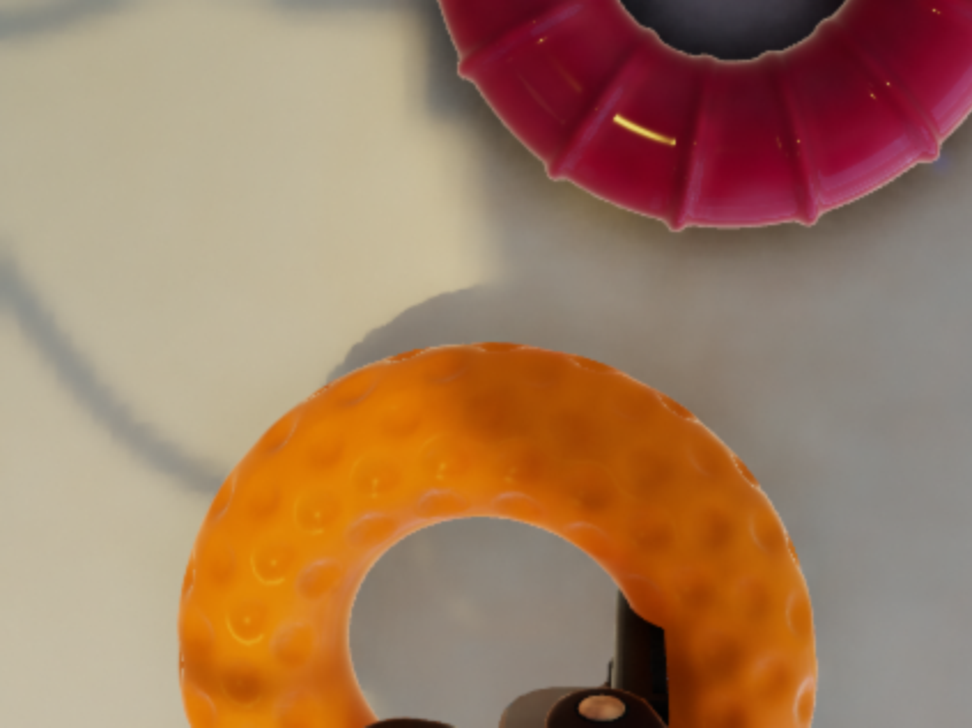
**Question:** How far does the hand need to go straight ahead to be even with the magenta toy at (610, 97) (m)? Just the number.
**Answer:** 0.016

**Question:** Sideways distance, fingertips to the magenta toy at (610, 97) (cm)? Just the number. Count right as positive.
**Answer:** -3.4

